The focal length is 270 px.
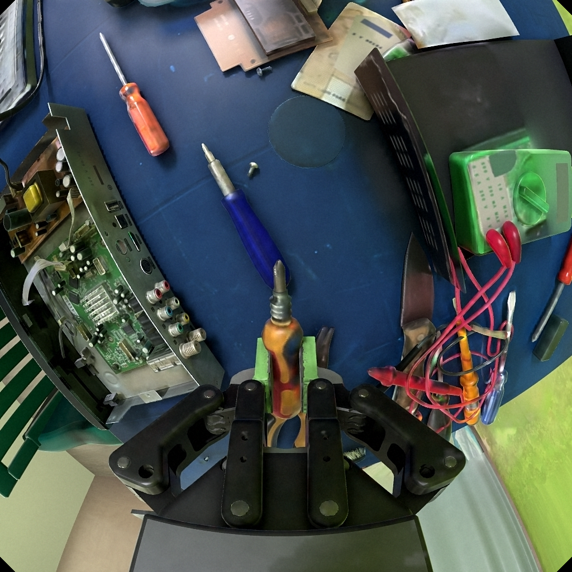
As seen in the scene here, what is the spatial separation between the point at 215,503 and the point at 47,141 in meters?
0.255

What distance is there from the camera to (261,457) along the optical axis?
3.06 inches

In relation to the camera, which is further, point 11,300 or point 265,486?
point 11,300

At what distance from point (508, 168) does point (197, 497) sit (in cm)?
23.5

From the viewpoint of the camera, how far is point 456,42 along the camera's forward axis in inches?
4.22

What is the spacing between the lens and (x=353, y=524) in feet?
0.188

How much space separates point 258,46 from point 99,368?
311 millimetres

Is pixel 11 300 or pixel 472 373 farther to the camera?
pixel 472 373

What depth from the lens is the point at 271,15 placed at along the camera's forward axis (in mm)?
108

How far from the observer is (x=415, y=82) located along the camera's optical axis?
0.129 metres

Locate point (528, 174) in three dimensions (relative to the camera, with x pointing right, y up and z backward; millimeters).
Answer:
(166, 77, -122)

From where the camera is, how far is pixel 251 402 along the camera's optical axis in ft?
0.341

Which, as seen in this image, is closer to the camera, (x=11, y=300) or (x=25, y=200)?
(x=25, y=200)

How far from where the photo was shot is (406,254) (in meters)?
0.181

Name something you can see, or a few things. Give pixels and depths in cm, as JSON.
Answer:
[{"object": "blue handled screwdriver", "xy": [262, 247], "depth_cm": 16.3}]

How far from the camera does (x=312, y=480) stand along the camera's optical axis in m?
0.068

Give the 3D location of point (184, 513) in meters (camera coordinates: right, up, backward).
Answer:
(-0.032, -0.071, -0.060)

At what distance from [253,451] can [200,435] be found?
0.150ft
